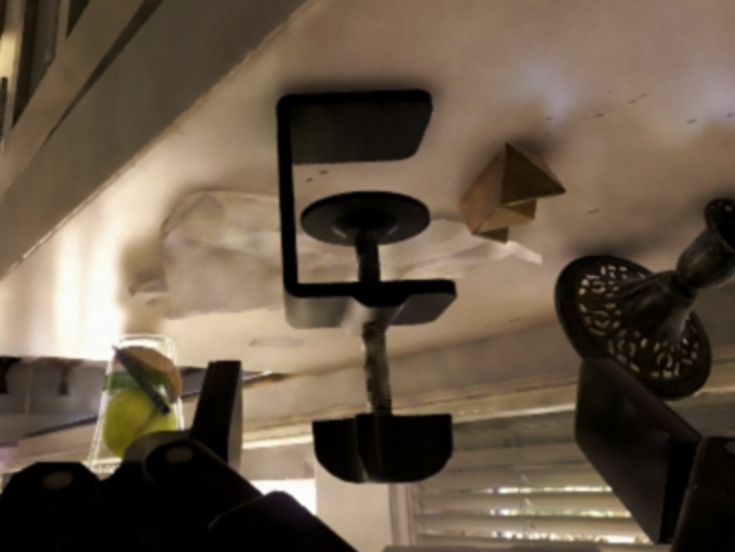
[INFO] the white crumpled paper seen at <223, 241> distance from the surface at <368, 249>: 10.9 cm.
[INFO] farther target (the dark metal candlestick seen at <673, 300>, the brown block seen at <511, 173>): The dark metal candlestick.
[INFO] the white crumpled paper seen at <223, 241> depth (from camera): 31.8 cm.
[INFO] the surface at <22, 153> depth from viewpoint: 48.5 cm.
